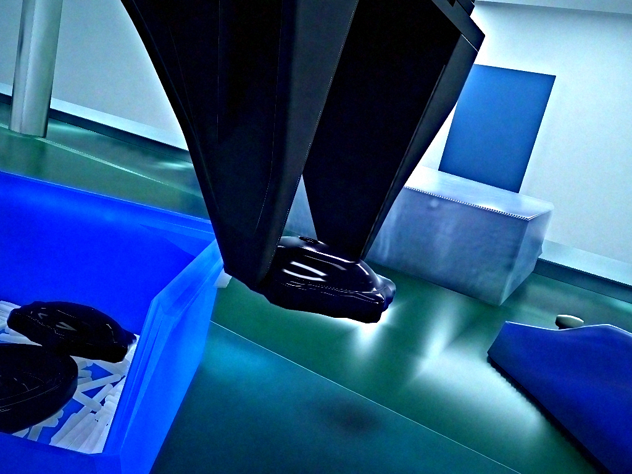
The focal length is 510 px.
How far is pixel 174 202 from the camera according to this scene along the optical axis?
0.702m

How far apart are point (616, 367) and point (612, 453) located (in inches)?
5.30

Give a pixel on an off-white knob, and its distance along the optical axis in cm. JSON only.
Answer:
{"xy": [569, 323], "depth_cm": 48.1}

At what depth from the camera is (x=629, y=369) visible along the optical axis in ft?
1.285

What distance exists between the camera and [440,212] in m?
0.572

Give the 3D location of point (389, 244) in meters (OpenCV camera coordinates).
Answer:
(0.088, 0.009, 0.612)

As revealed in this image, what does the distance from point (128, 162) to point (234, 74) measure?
0.913 metres

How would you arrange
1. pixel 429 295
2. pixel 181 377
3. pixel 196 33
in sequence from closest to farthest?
pixel 196 33 → pixel 181 377 → pixel 429 295

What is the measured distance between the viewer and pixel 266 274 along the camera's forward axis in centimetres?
12.3

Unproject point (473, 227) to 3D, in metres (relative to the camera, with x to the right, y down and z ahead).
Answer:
(0.172, -0.010, 0.556)

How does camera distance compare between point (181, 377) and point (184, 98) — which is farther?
point (181, 377)

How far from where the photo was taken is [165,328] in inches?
4.81

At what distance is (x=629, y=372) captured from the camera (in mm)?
386

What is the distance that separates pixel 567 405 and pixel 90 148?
0.977 m

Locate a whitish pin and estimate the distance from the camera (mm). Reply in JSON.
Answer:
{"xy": [115, 379], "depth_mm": 200}

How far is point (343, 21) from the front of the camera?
0.105 metres

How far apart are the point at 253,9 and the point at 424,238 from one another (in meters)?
0.492

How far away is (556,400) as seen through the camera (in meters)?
0.332

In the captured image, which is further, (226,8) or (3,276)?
(3,276)
